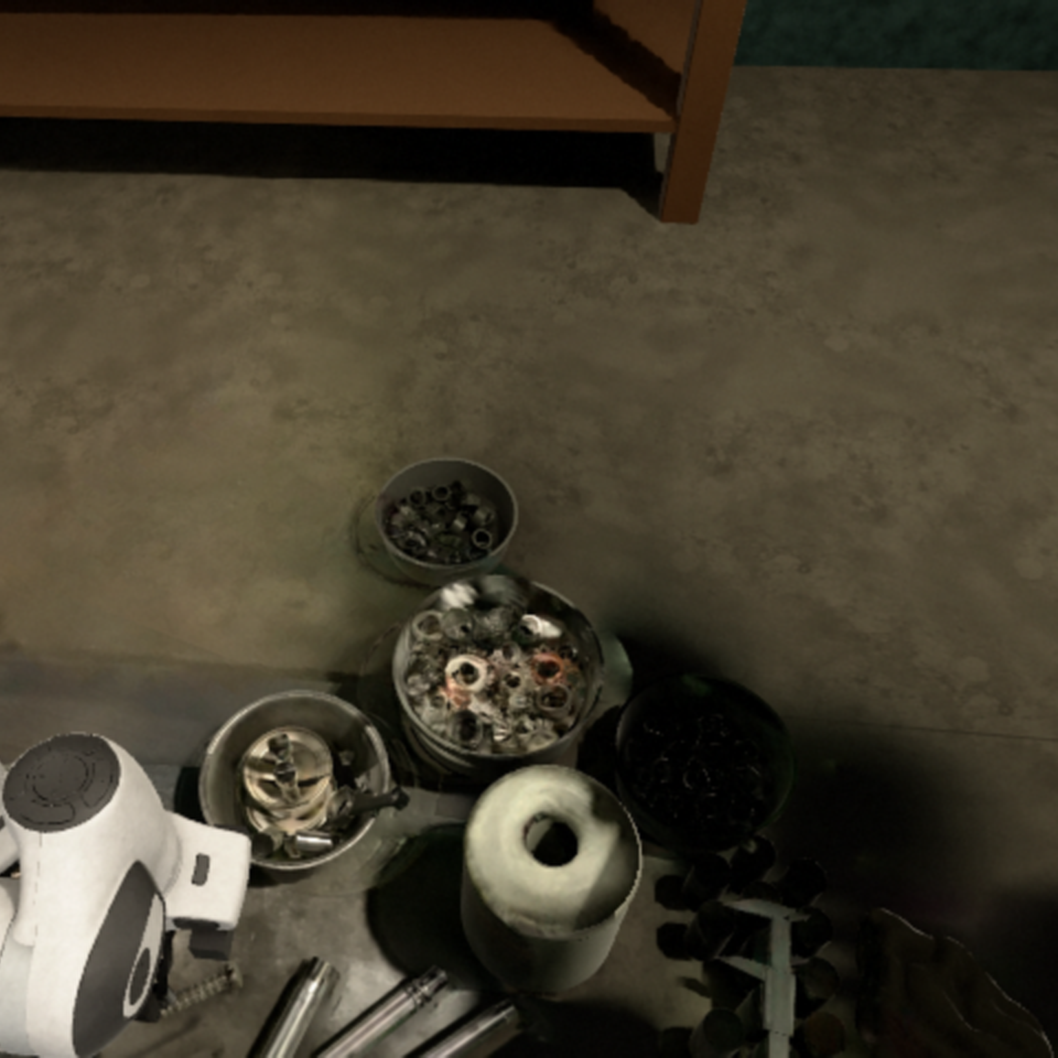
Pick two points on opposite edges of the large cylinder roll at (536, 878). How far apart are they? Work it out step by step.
Actual span ≈ 16.9 cm
Edge pixels: (462, 875), (639, 883)
Span in the image = √((639 − 462)² + (883 − 875)²) = 177 px
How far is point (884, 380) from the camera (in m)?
1.695
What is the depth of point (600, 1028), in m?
1.118
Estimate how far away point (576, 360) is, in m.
1.757
